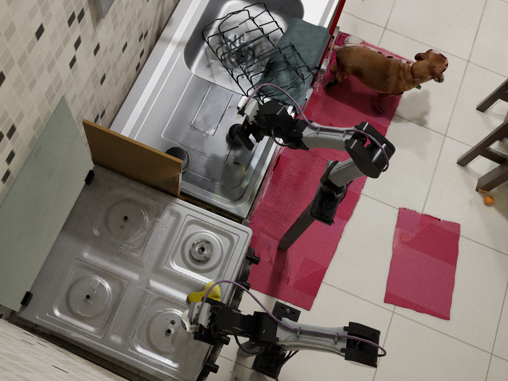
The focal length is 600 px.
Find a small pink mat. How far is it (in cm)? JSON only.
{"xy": [434, 272], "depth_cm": 275.0}
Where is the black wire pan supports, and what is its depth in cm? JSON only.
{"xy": [262, 31], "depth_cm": 218.4}
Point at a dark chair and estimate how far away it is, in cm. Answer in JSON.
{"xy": [484, 150], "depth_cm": 274.9}
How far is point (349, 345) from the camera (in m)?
1.45
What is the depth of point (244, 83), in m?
2.21
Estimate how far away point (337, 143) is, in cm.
160.7
